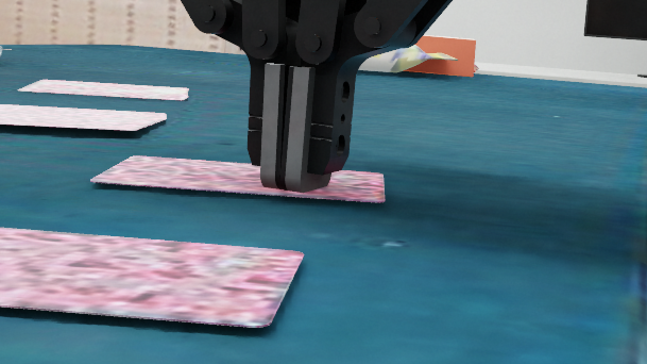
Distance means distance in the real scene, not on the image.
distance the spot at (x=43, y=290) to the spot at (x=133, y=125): 0.258 metres
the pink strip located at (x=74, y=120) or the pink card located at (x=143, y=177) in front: The pink card
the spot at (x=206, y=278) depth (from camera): 0.200 metres
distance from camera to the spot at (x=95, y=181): 0.300 metres
